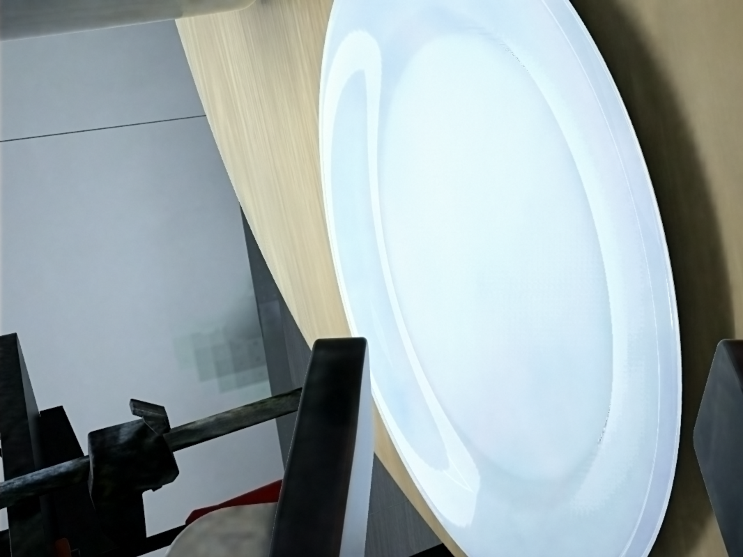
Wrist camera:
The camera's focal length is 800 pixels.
To be level with the spot at pixel [426, 194], the gripper must still advance 12.6cm.
Centering the tool tip on the spot at pixel [665, 116] calls for a sideways translation of 2.8cm right.
The spot at pixel [146, 471] is positioned to the gripper's left.
